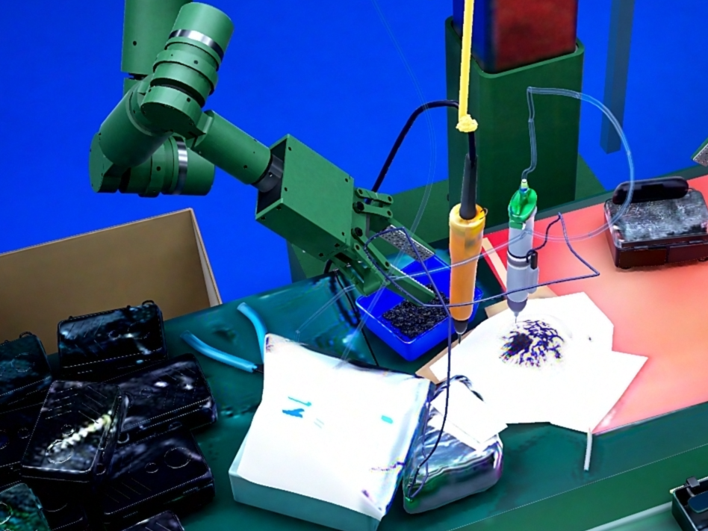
Query: What's the spatial distance between the black case @ (86,437) and the dark hard case @ (642,237)?
A: 0.7 meters
B: 0.4 meters
Result: A
Query: Q: distance between the spot at pixel (238,290) and the spot at pixel (146,199) in metres? A rough figure will do.
Result: 0.3 meters
Query: In the actual world, the spot at pixel (86,425) is how far from the spot at pixel (513,490)?
A: 0.4 meters
B: 0.3 meters
Result: A
Query: Distance of the spot at pixel (86,425) from the lens?
A: 0.7 meters
B: 1.0 meters
C: 1.4 meters
D: 0.4 meters
Result: C
Query: Going by depth from the camera, is the black case @ (86,437) the nearer one relative to the dark hard case @ (642,237)?
A: No
B: Yes
Result: B
